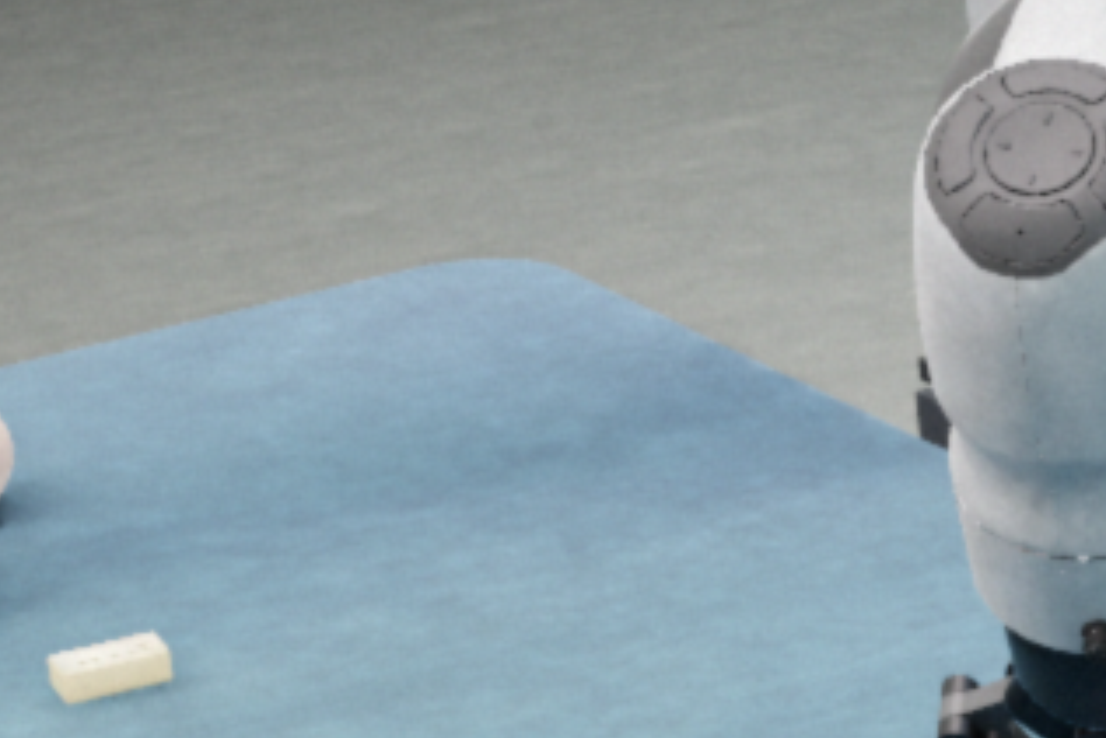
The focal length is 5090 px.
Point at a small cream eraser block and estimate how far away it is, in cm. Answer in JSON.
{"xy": [89, 669], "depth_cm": 198.7}
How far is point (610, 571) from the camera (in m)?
2.085
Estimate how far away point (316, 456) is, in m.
2.265
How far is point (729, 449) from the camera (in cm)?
222.4
